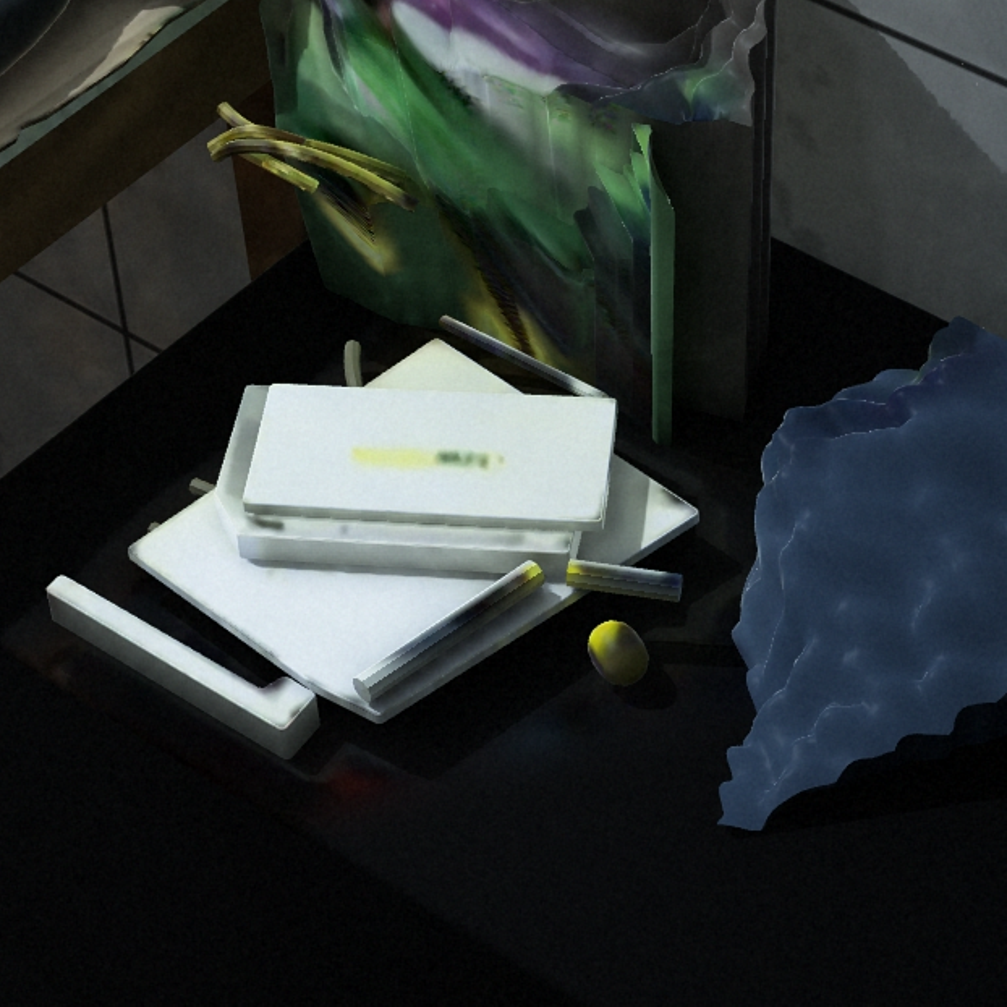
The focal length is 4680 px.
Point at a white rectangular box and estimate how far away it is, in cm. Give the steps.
Pixel: (526, 473)
Opposite edges: (255, 446), (611, 465)
Span in pixels = √((611 - 255)² + (465 - 446)²) = 357 px
Real span ≈ 15.4 cm
Depth = focal length · real span / span in pixels = 4680 · 15.4 / 357 = 201.9 cm
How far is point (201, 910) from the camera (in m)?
2.004
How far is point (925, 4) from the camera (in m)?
1.993
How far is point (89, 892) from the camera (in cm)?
207.3
